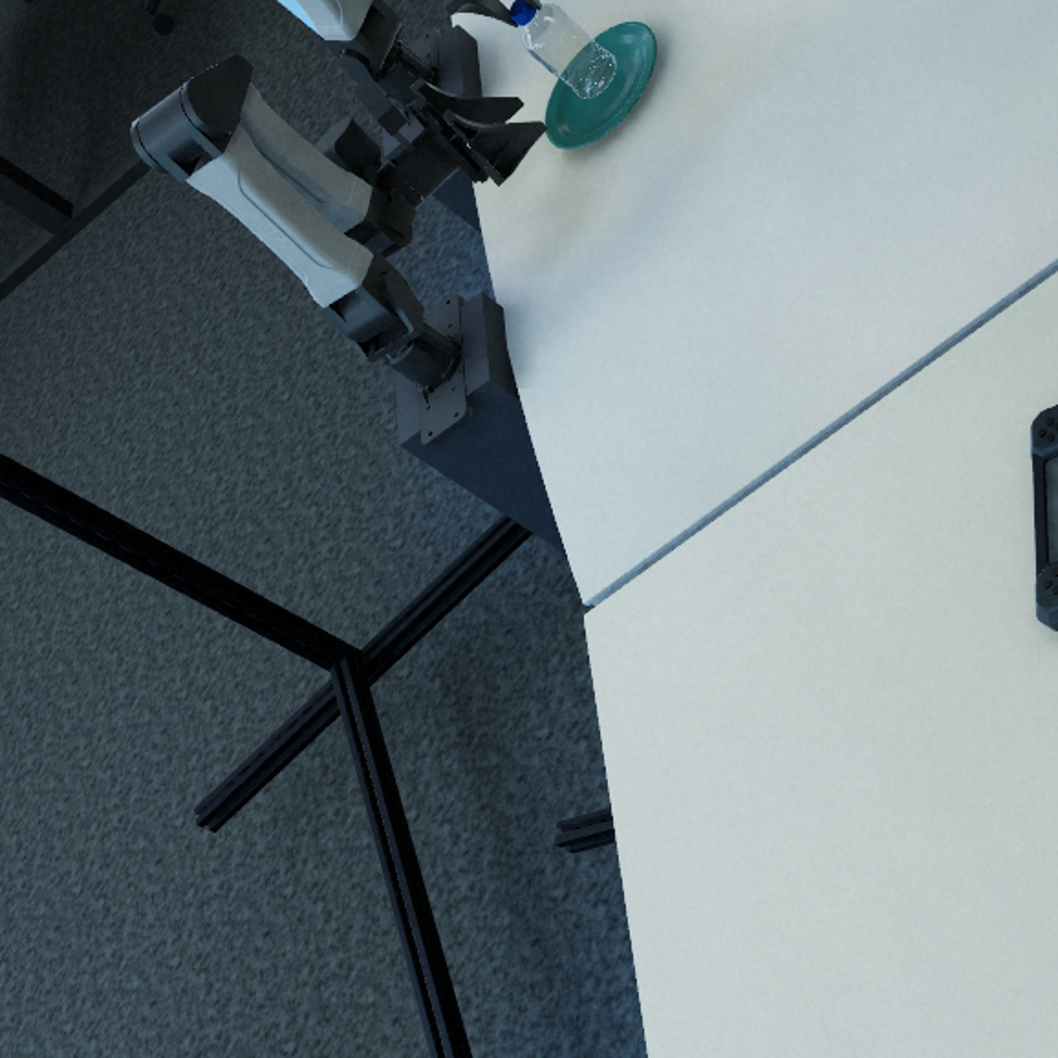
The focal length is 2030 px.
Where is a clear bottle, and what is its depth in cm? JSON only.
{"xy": [555, 37], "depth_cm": 224.4}
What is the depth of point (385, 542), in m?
3.63
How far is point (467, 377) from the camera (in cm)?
222.3
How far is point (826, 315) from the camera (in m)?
1.94
